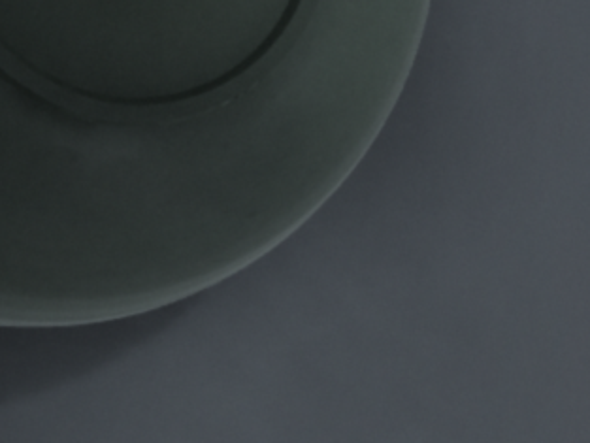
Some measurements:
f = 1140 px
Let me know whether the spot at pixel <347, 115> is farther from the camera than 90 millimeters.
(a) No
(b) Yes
b
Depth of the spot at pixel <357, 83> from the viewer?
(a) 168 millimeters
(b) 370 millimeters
a
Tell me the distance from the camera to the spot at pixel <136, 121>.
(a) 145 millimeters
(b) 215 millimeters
a
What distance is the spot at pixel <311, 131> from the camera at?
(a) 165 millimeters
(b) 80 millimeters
a
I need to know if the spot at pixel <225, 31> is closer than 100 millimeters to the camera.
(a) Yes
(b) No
b
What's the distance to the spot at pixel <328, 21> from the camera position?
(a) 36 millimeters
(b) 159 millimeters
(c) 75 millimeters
b
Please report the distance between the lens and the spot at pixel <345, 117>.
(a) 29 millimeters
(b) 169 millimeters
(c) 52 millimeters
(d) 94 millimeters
b
